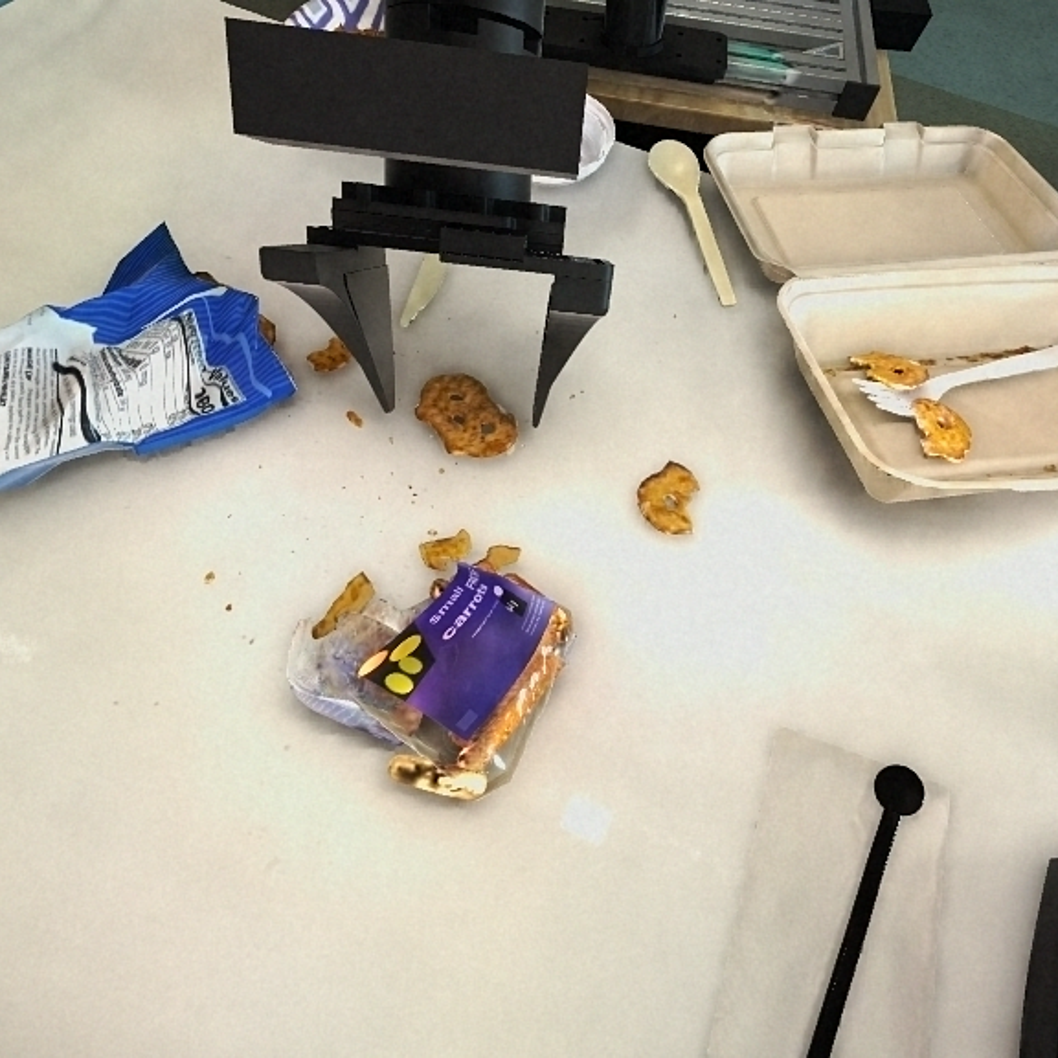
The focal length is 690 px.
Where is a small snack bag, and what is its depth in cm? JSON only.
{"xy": [452, 693], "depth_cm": 26.6}
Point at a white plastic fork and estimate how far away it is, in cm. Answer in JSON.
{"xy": [945, 381], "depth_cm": 39.1}
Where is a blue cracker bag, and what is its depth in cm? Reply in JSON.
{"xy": [186, 329], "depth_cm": 33.7}
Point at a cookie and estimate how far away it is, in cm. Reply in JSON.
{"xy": [439, 406], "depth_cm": 36.9}
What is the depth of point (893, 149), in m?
0.493
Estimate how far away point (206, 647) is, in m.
0.307
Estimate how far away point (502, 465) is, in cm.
36.4
